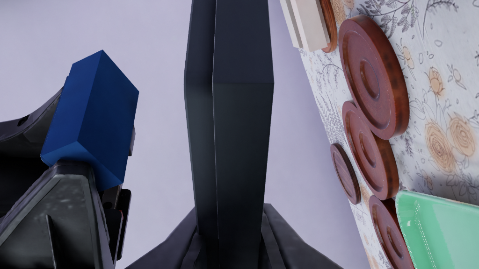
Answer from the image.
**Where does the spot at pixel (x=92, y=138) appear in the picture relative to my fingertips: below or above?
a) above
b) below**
a)

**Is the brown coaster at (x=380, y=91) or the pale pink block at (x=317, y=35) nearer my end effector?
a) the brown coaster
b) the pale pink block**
a)

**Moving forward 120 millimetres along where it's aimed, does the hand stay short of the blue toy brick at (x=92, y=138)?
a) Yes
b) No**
b)

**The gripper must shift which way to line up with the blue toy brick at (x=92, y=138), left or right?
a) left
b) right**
a)

